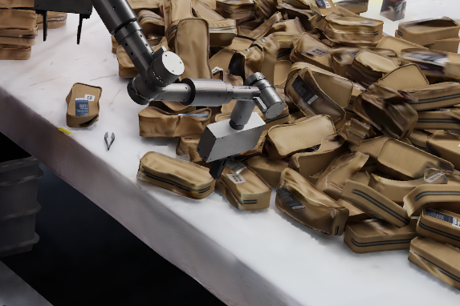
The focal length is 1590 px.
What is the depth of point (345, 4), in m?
4.83
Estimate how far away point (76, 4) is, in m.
4.05
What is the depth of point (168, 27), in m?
4.25
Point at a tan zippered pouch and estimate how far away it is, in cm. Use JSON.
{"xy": [88, 106], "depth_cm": 413.8}
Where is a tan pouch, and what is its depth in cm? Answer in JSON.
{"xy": [187, 174], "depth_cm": 385.3}
